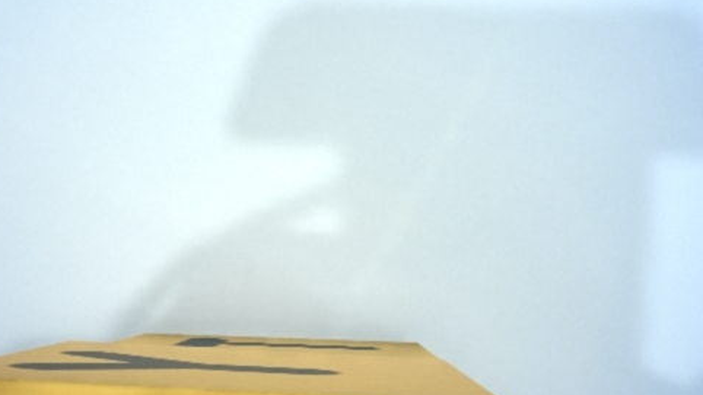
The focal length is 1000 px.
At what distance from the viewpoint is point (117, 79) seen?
182 millimetres

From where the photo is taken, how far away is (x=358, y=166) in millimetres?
182

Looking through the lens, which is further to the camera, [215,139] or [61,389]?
[215,139]

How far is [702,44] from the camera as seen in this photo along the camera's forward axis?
0.184m

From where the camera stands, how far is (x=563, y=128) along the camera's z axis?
18.3 centimetres

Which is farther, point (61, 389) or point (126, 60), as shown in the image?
point (126, 60)

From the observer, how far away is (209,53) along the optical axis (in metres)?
0.183

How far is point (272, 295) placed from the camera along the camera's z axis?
0.588 ft

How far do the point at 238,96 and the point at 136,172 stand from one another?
23 millimetres

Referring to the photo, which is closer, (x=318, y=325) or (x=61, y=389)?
(x=61, y=389)

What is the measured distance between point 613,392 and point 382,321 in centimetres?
4.2

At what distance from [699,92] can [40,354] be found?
129 mm

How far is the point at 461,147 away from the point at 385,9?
29 mm

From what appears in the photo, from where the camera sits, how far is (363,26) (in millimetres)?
184

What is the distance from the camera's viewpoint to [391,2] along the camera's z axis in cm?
18.4

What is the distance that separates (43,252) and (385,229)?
0.062m

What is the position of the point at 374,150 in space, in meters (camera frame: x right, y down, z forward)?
(0.004, -0.008, 0.182)

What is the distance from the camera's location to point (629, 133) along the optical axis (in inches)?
7.20

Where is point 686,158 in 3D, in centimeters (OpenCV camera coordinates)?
(6.0, -0.7, 18.3)

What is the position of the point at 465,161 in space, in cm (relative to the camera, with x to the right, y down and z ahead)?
(2.1, -0.7, 18.2)

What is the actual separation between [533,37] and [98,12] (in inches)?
3.14
